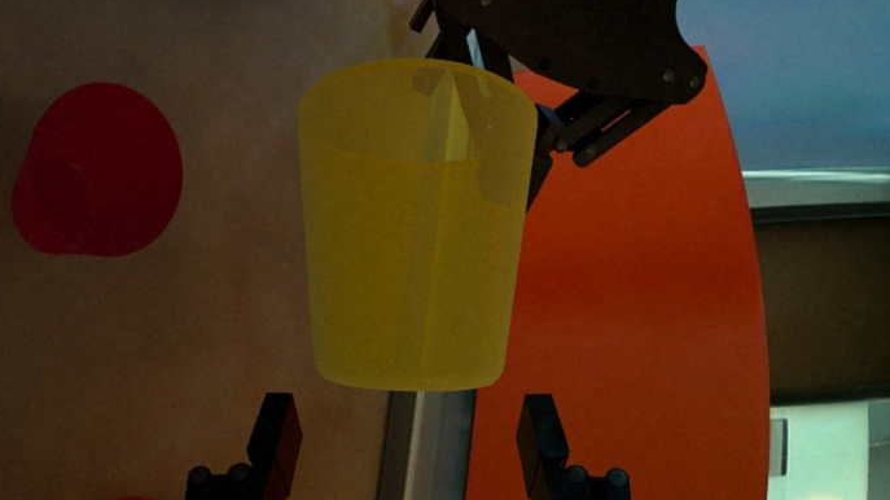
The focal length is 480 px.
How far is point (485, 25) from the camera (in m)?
0.109
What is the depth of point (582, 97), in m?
0.137
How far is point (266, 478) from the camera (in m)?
0.099
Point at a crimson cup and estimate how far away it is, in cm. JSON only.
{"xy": [90, 161], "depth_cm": 21.1}
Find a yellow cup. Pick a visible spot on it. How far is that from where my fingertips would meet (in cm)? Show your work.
Where the fingertips would meet: pixel (407, 425), depth: about 12.4 cm
Yellow cup: pixel (430, 211), depth: about 11.0 cm
Forward = object depth - fingertip depth = 11.0 - 12.4 = -1.4 cm
Right of the fingertips: about 0.6 cm
Down from the fingertips: about -5.4 cm
Distance = sqrt(forward^2 + right^2 + down^2) = sqrt((-1.4)^2 + 0.6^2 + (-5.4)^2) = 5.6 cm
